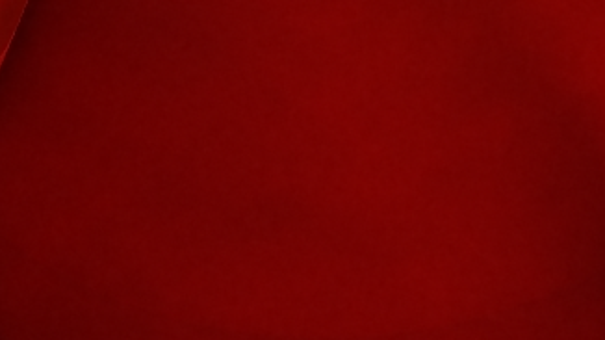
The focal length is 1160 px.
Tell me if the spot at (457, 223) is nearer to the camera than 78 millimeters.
No

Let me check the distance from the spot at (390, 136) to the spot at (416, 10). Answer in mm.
Roughly 19 millimeters

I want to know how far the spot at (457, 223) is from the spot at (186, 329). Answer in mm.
Roughly 36 millimeters

